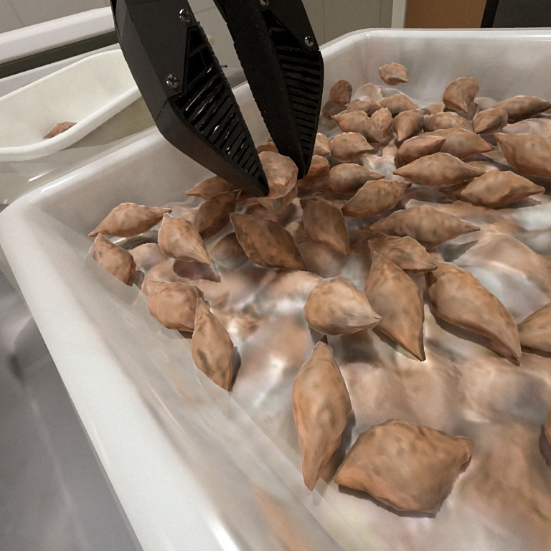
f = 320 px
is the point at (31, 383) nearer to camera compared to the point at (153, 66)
no
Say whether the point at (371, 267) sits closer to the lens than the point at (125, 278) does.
yes
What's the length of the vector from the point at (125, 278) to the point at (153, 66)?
That's roughly 115 millimeters.
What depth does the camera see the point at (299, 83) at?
Estimated at 144 millimeters.
